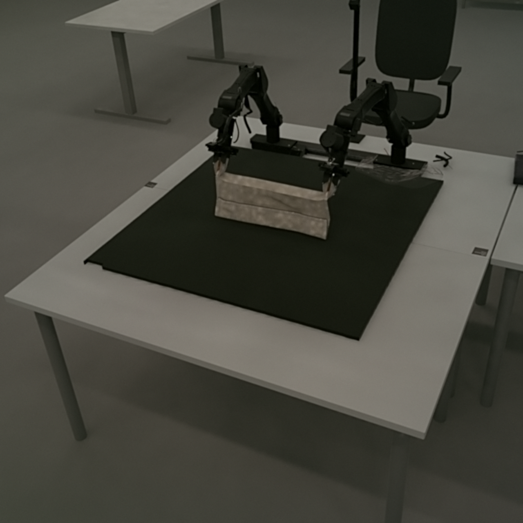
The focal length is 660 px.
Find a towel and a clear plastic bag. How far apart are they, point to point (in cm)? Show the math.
Towel: pixel (265, 197), depth ≈ 236.4 cm
Clear plastic bag: pixel (416, 182), depth ≈ 254.6 cm
Difference across the image ≈ 58.7 cm
Depth difference = 254.6 − 236.4 = 18.2 cm
Total distance = √(difference across the image² + depth difference²) = √(58.7² + 18.2²) = 61.5 cm
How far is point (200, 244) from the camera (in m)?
2.319
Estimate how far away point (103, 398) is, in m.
2.752
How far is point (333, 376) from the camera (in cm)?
177.6
